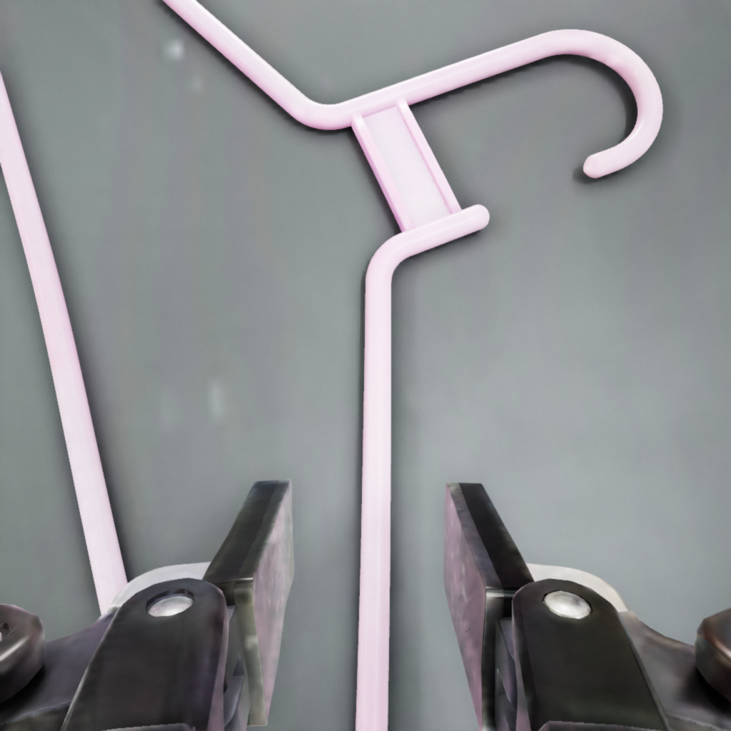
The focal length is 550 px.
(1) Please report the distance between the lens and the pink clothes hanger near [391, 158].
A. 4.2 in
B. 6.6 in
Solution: B
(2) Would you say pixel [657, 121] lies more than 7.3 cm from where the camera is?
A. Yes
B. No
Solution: A
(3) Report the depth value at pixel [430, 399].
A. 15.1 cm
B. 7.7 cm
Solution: A
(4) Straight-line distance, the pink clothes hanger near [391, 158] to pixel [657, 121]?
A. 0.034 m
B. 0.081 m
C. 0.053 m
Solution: B
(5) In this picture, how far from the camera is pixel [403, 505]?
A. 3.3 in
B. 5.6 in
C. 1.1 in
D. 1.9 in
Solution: B
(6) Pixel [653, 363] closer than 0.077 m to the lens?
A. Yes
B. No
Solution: B
